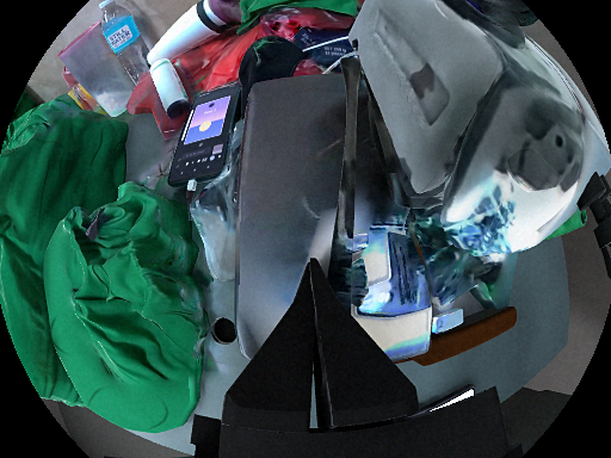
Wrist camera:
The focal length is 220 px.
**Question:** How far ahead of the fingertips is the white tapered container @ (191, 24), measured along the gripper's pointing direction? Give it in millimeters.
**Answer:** 266mm

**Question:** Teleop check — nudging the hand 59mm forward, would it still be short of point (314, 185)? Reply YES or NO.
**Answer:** NO

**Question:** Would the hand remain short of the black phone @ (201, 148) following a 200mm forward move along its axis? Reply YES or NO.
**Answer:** NO

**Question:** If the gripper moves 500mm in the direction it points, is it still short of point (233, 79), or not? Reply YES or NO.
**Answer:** NO

